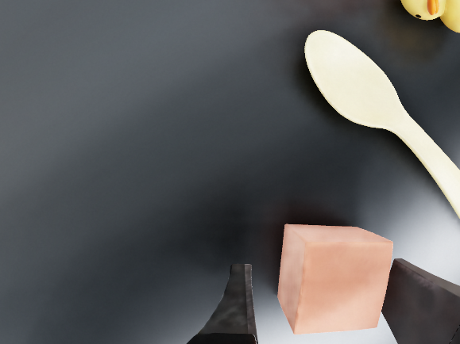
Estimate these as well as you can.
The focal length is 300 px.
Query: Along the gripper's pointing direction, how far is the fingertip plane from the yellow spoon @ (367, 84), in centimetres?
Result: 3.5 cm
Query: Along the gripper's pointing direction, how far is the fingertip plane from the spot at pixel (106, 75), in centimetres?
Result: 3.8 cm
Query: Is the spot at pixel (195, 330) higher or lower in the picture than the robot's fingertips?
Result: Lower
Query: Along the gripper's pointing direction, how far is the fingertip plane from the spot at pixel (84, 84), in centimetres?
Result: 3.7 cm
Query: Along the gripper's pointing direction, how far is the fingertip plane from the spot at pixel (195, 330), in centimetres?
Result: 0.9 cm
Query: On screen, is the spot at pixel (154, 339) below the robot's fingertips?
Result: Yes
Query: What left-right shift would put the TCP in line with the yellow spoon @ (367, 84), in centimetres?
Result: 2.8 cm to the right
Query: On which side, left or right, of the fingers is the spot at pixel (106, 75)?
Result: Left
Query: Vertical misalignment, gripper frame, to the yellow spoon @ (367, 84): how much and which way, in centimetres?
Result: 7.9 cm up
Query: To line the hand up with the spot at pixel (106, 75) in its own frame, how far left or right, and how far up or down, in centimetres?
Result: 9.2 cm to the left, 8.2 cm up
